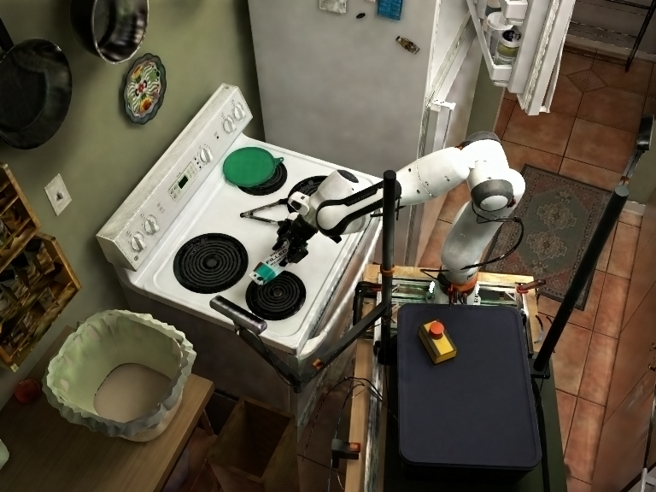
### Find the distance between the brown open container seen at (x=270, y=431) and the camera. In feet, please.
7.1 ft

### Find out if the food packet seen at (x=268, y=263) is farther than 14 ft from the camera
no

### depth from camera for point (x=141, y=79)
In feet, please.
6.6 ft

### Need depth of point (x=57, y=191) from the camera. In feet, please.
6.0 ft

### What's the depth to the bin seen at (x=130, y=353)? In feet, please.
6.3 ft

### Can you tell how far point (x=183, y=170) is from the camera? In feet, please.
7.2 ft

